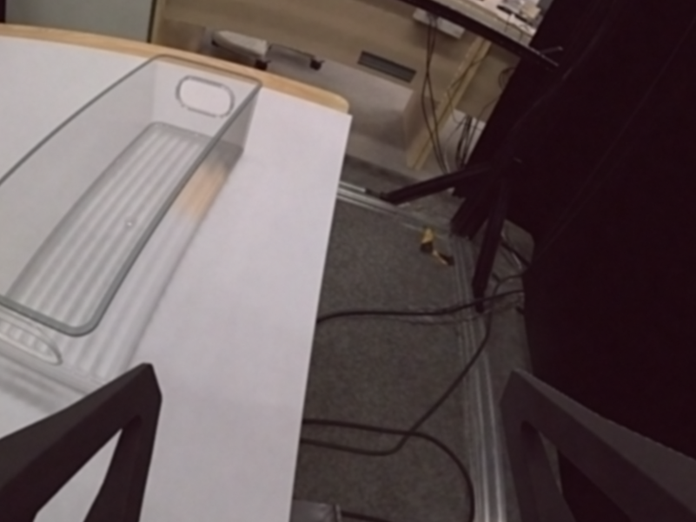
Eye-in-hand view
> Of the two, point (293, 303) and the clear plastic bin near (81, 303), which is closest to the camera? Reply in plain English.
Going with the clear plastic bin near (81, 303).
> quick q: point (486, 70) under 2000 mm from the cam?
yes
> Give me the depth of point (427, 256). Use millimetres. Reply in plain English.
Looks like 1356 mm.
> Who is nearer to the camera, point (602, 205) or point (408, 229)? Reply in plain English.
Point (602, 205) is nearer the lens.
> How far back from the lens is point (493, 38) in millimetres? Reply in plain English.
Its depth is about 993 mm.
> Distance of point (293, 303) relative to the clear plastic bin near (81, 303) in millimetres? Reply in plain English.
Close to 135 mm.
